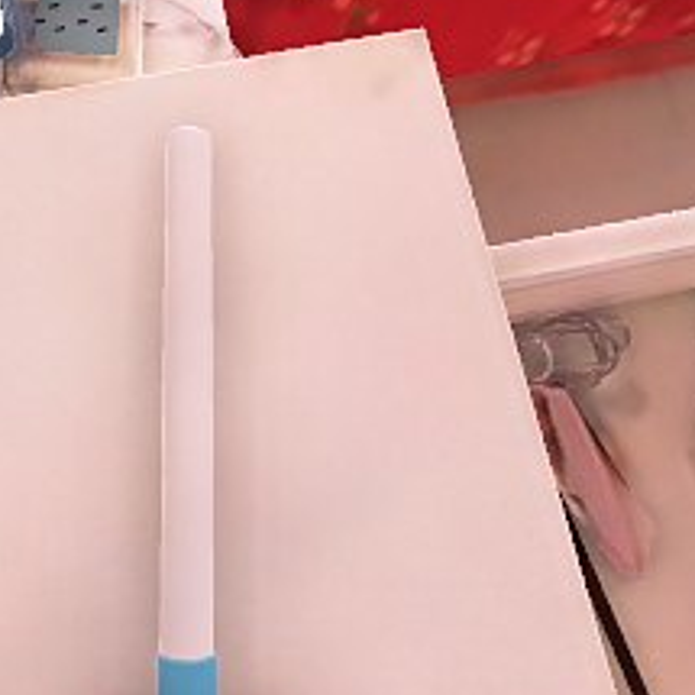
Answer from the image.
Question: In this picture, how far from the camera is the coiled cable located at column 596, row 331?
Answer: 29.7 centimetres

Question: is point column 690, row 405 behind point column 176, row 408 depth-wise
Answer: yes

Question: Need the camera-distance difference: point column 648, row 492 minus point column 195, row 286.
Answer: 20.3 centimetres

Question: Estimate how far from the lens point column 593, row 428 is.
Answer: 29.7 centimetres

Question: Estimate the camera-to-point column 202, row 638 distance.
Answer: 8.2 centimetres

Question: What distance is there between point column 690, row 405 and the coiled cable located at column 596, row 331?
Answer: 5.5 centimetres

